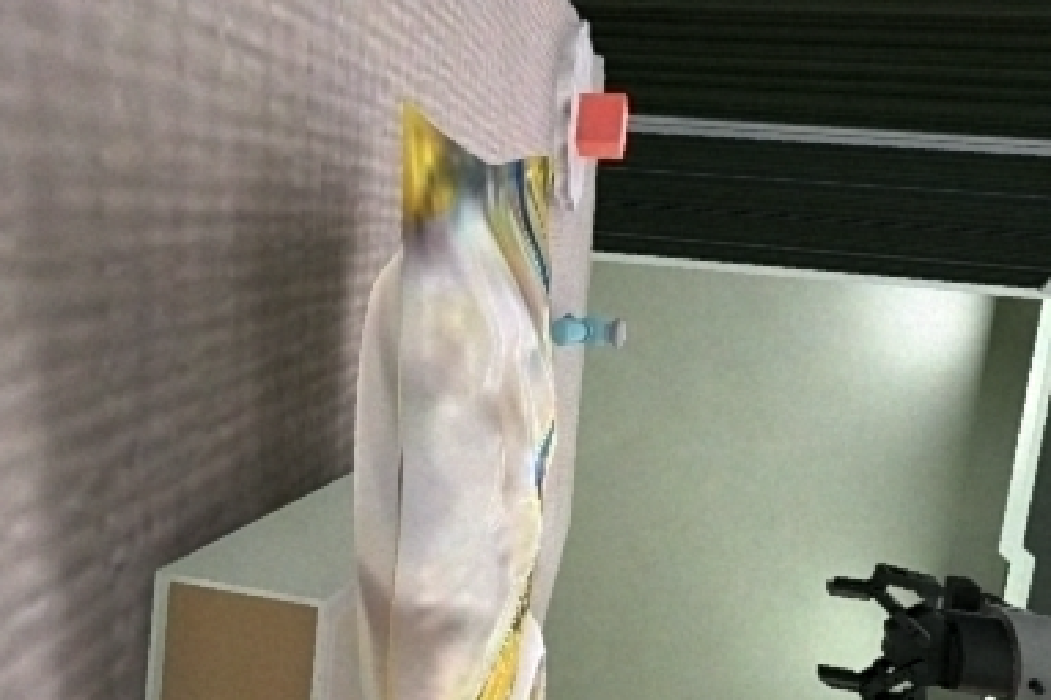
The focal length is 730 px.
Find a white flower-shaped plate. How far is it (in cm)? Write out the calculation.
Pixel: (572, 64)
Edges: (566, 211), (577, 22)
Apparent size = √((577 − 566)² + (211 − 22)²) = 189 px
Real size ≈ 17.5 cm
Depth = focal length × real size ÷ apparent size = 730 × 17.5 ÷ 189 = 67.6 cm
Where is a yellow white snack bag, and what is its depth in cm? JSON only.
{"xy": [481, 220], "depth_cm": 15.3}
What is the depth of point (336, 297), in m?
0.24
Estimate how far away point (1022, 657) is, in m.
0.68
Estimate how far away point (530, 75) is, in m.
0.54
